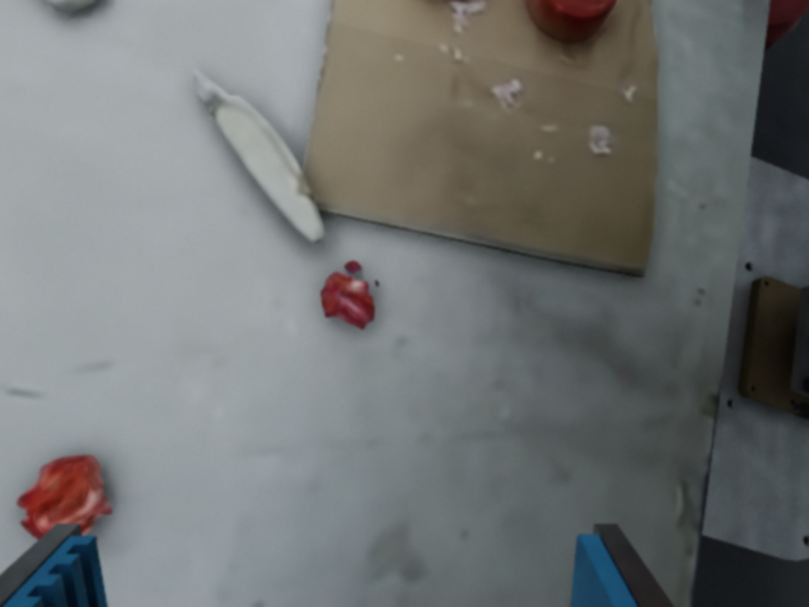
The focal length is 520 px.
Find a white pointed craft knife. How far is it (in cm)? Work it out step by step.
Position in the image: (241, 117)
Endpoints: (243, 164), (281, 137)
Span in the image = √((281 - 243)² + (164 - 137)²) = 47 px
True span ≈ 1.7 cm
Depth = focal length × true span / span in the image = 520 × 1.7 / 47 = 18.8 cm
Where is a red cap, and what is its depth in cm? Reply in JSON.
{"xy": [573, 5], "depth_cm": 22.0}
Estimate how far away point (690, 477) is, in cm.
20.8
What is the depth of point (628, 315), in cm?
21.7
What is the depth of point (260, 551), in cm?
17.4
